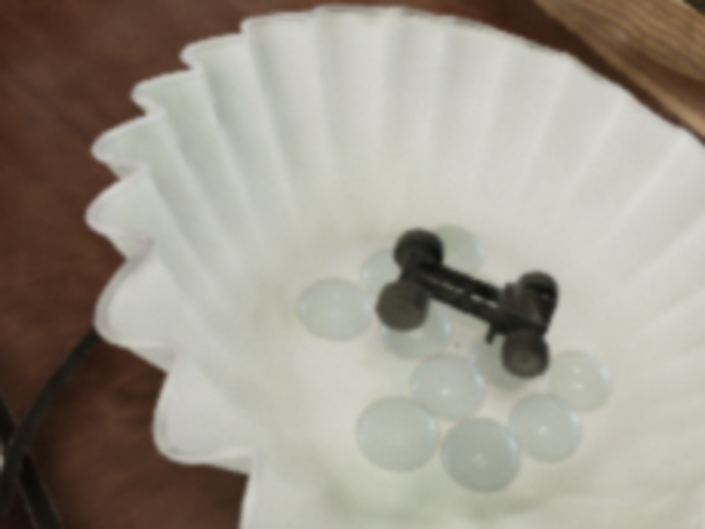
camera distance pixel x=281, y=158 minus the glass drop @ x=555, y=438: 3.1 cm
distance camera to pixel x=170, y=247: 12.6 cm
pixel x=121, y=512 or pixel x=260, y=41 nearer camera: pixel x=121, y=512
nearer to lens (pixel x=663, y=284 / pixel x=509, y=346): pixel x=509, y=346
